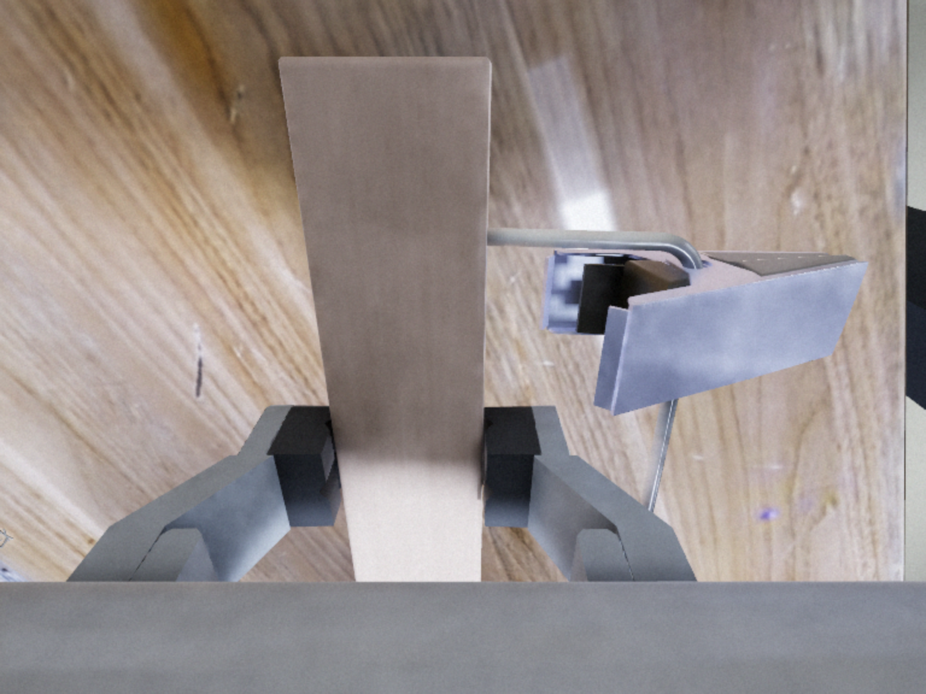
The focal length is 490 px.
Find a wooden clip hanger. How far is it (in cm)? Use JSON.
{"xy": [423, 194], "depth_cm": 7.0}
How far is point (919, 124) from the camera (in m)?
0.937
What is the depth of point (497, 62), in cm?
15.5
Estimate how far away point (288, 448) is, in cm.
8.6
